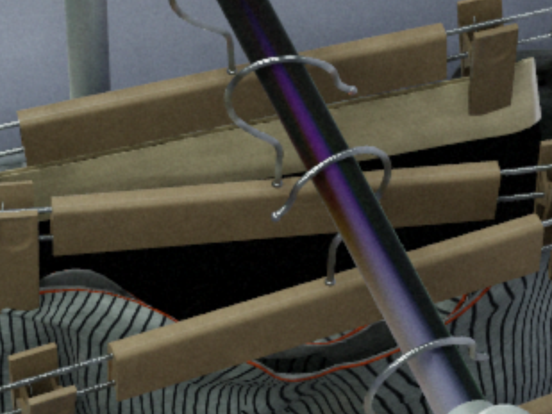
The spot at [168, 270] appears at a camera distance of 1.35 m.
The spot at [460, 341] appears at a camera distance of 1.08 m.
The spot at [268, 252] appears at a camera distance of 1.36 m.
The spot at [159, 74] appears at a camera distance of 1.88 m.
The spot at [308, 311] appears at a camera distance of 1.19 m.
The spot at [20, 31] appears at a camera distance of 1.82 m.
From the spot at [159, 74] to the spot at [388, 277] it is 0.80 m.
